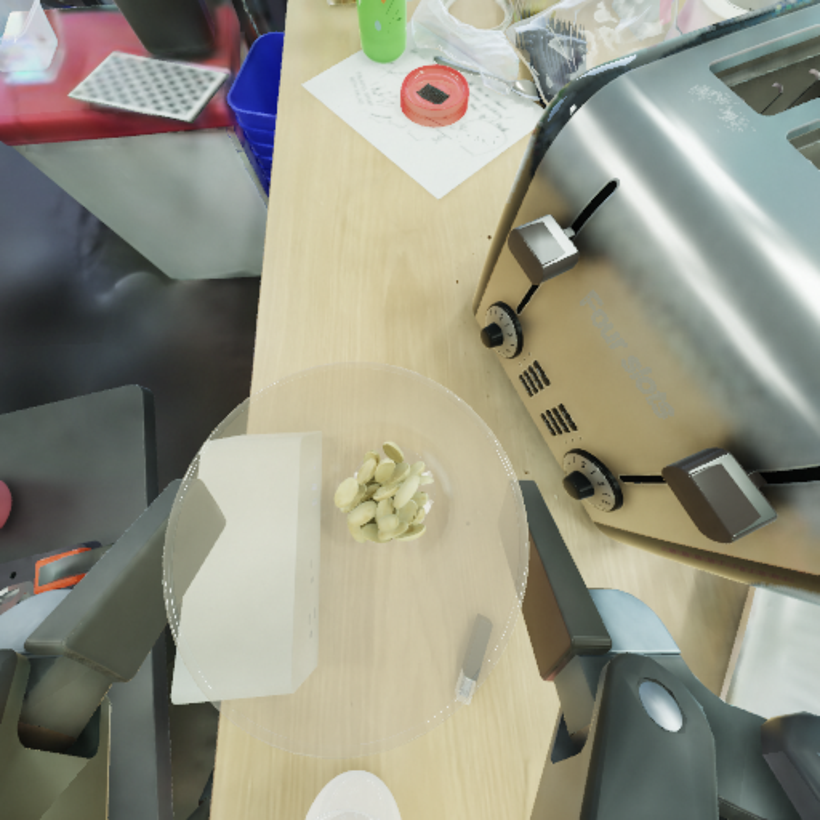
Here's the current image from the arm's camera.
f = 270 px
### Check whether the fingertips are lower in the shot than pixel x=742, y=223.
Yes.

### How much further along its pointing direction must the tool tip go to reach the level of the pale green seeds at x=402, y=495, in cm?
2.5 centimetres forward.

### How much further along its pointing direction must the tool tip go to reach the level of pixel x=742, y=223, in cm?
6.0 centimetres forward.

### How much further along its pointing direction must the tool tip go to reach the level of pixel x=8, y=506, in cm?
10.2 centimetres forward.

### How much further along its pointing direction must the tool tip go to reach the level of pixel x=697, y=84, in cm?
11.3 centimetres forward.

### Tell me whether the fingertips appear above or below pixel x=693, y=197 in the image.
In the image, the fingertips are below pixel x=693, y=197.

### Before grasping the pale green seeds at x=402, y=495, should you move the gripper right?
Yes.

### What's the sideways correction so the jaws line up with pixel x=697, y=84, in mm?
Probably 141 millimetres to the right.

